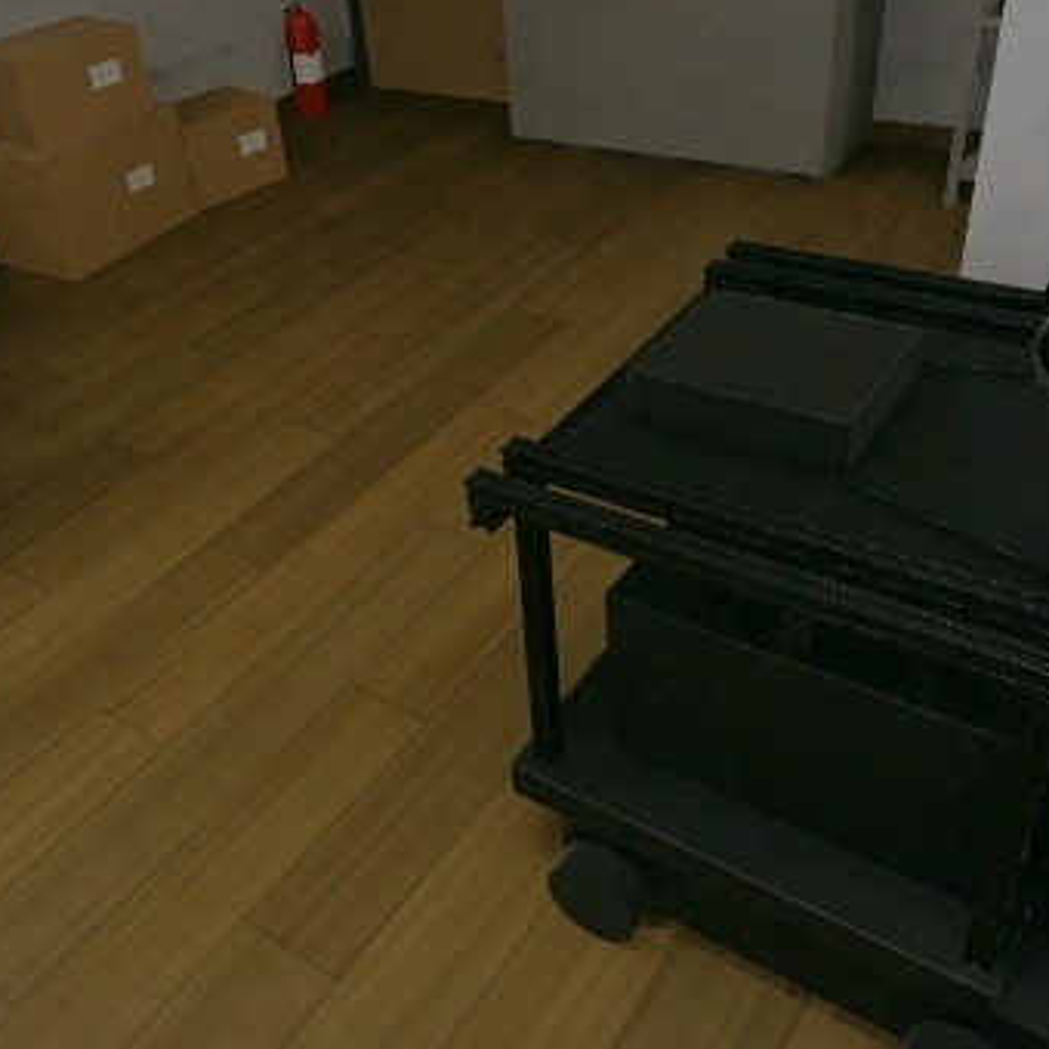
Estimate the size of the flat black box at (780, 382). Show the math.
Real size ≈ 28.5 cm
Edge pixels: (642, 355), (894, 405)
Size in the image = √((894 - 642)² + (405 - 355)²) = 257 px
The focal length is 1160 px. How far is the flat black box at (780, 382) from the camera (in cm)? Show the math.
Distance = focal length · real size / size in the image = 1160 · 28.5 / 257 = 128.6 cm
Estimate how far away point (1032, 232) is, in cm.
171.9
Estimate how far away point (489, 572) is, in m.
2.35
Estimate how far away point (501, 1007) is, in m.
1.58
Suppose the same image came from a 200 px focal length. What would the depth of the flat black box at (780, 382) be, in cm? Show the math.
Distance = focal length · real size / size in the image = 200 · 28.5 / 257 = 22.2 cm
